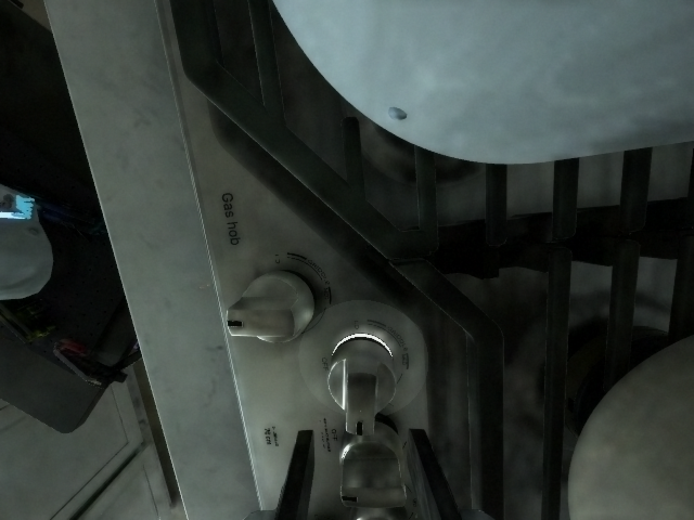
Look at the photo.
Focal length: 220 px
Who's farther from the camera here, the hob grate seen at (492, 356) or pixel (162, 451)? pixel (162, 451)
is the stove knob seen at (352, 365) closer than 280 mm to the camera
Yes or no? yes
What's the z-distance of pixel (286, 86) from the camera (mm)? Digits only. 157
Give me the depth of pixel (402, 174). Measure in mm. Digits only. 165
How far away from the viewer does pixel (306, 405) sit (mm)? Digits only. 165
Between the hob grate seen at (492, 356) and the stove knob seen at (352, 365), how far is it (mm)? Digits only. 77
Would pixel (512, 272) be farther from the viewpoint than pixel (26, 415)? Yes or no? no
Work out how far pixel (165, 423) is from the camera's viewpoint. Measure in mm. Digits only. 178
